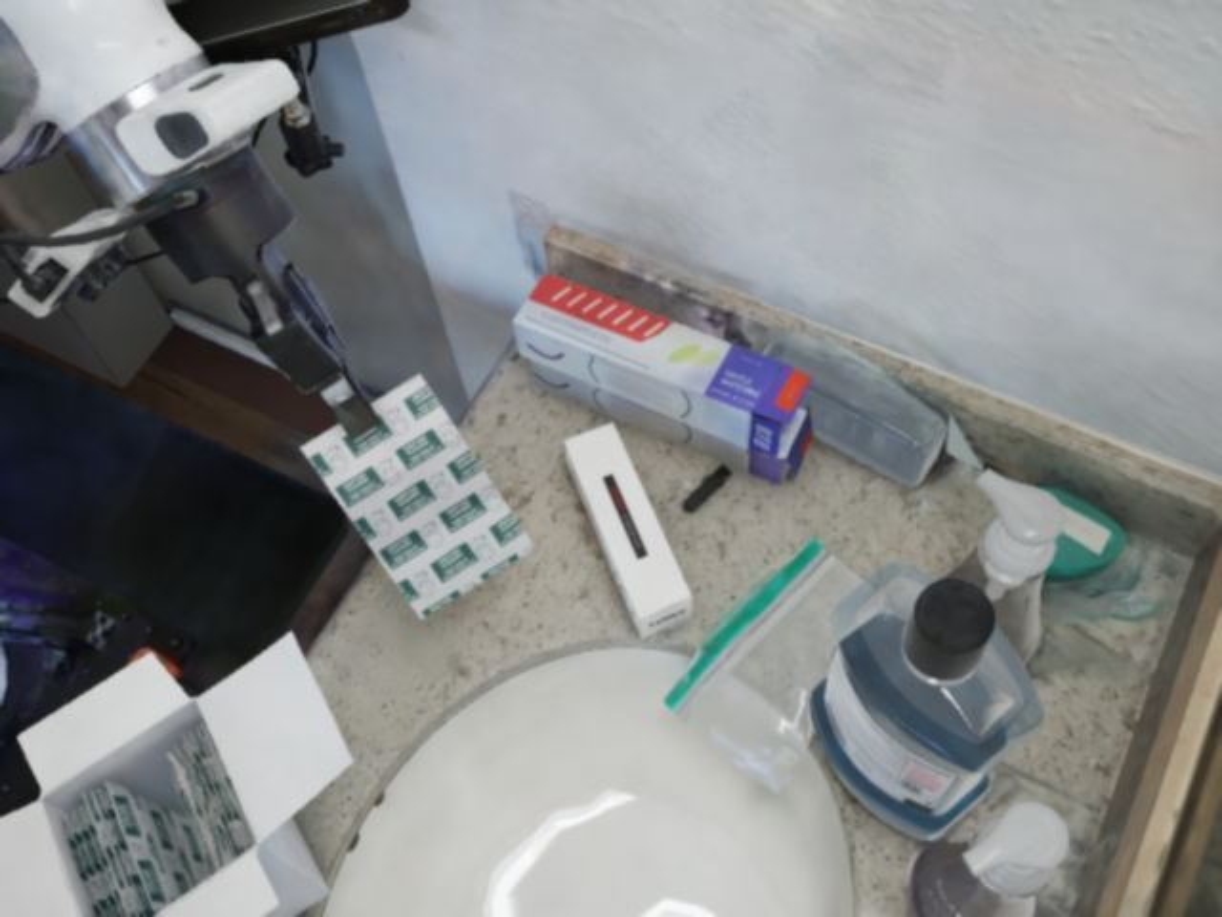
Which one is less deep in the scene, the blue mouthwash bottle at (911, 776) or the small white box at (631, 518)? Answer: The blue mouthwash bottle.
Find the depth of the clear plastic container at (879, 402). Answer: 95.1 cm.
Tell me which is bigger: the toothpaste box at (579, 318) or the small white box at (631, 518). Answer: The toothpaste box.
